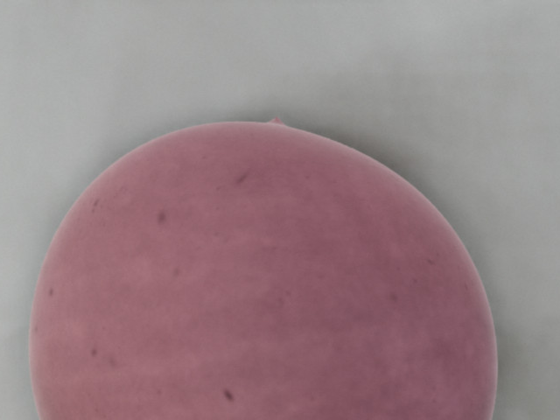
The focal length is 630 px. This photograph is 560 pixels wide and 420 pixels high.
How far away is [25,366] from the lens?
0.396ft

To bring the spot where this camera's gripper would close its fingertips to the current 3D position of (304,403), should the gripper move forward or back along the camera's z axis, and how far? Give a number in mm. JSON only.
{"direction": "back", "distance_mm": 17}

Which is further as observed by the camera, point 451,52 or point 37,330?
point 451,52

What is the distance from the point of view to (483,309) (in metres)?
0.079

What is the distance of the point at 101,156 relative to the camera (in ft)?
0.401

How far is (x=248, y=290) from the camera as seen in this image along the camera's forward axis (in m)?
0.068

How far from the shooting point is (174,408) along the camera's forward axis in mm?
68

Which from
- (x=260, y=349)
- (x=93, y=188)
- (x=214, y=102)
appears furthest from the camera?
(x=214, y=102)

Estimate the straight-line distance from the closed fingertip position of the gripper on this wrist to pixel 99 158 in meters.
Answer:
0.060

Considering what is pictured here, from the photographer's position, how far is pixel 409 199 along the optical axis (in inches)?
3.20

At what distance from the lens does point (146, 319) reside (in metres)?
0.071

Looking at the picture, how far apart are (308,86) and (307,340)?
69 millimetres

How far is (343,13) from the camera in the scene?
0.124m

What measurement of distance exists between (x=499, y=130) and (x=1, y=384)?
10.8cm

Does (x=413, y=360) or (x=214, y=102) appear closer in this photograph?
(x=413, y=360)

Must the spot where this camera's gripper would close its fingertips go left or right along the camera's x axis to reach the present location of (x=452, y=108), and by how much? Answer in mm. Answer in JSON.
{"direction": "right", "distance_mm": 37}

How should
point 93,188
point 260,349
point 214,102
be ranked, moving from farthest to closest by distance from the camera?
1. point 214,102
2. point 93,188
3. point 260,349

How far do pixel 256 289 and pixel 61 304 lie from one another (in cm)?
2.9

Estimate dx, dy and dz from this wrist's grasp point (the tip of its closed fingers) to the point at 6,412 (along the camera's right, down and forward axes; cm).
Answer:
(-4.9, 1.7, 3.9)

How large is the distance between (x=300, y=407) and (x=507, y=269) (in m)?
0.072

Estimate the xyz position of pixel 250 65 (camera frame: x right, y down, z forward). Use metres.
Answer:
(-0.006, -0.028, 0.123)

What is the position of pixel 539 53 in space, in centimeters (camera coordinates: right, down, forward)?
(5.0, -3.0, 12.4)

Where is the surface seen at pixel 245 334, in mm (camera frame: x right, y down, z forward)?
(-4, 13, 66)

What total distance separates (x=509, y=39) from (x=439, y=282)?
0.070 m

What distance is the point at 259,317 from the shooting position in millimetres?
67

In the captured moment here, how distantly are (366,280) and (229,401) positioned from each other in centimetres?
1.9
